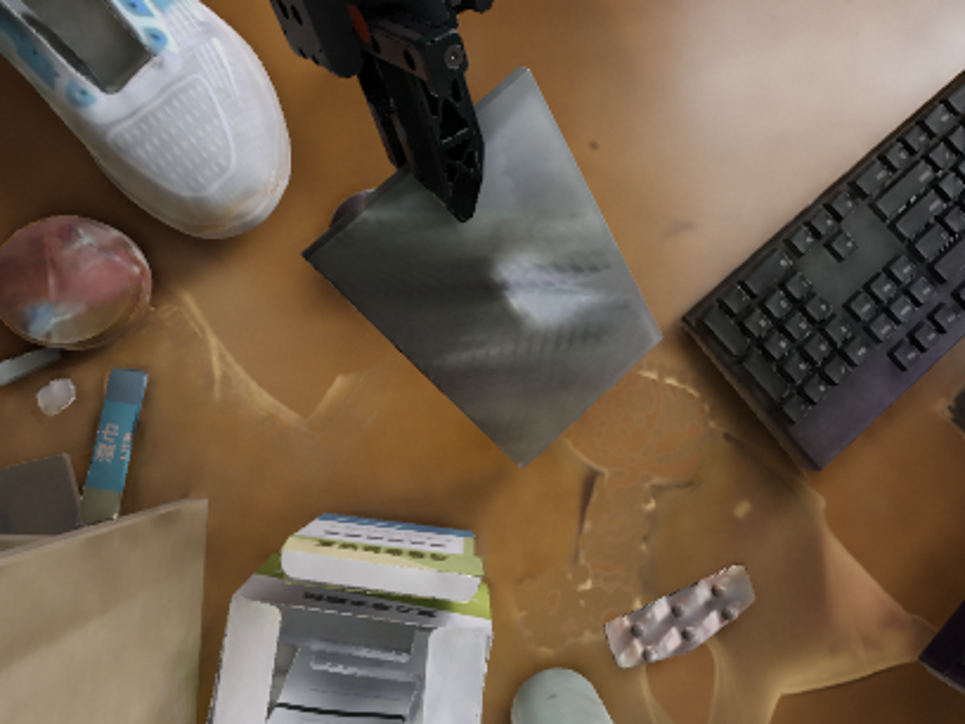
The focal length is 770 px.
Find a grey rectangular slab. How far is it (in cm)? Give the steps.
Location: (535, 344)
Endpoints: (410, 361), (595, 203)
Size in the image = sqrt((595 - 410)^2 + (361 - 203)^2) = 243 px
True size: about 10.8 cm
Depth = focal length * true size / size in the image = 770 * 10.8 / 243 = 34.2 cm
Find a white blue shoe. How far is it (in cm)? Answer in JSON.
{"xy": [93, 10], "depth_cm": 42.4}
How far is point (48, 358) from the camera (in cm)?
44.8
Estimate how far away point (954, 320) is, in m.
0.506
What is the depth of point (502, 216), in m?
0.317
